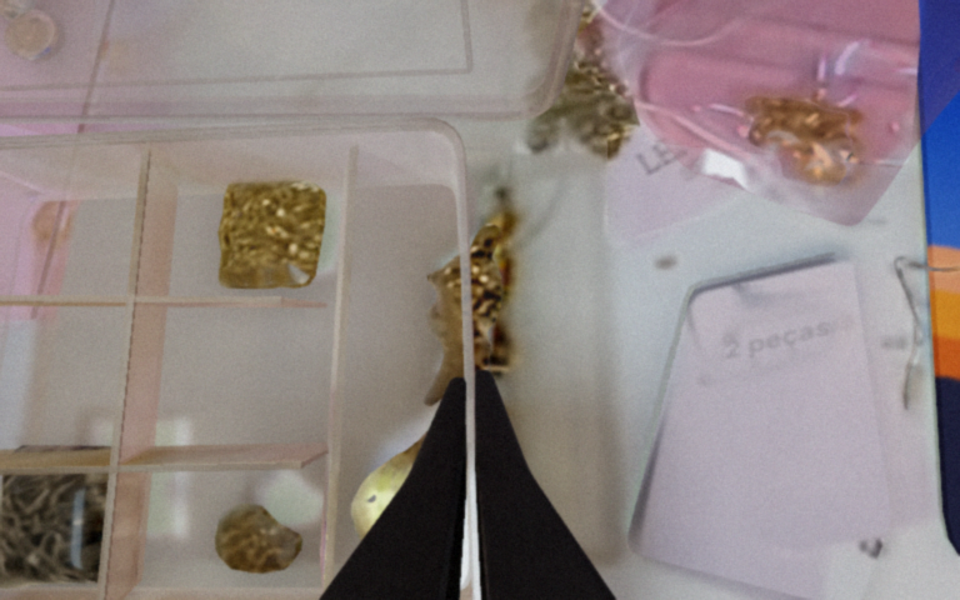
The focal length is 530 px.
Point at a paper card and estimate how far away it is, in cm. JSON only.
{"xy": [718, 491], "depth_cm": 14.3}
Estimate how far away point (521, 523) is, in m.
0.07
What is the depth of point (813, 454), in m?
0.14
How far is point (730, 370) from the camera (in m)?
0.15
